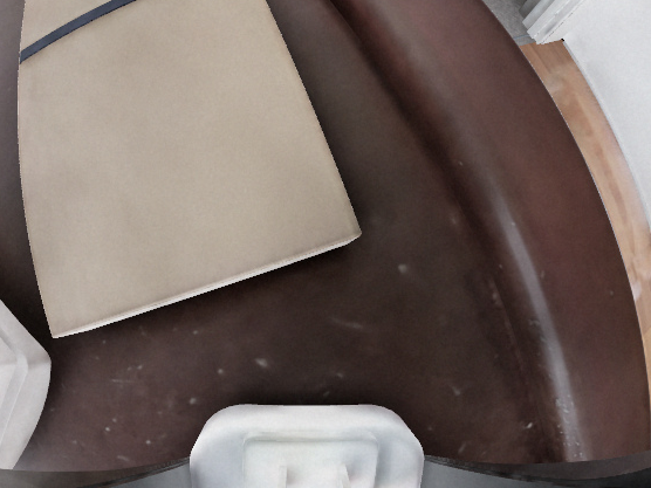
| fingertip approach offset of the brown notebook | 1.0 inches |
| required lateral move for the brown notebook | Left |
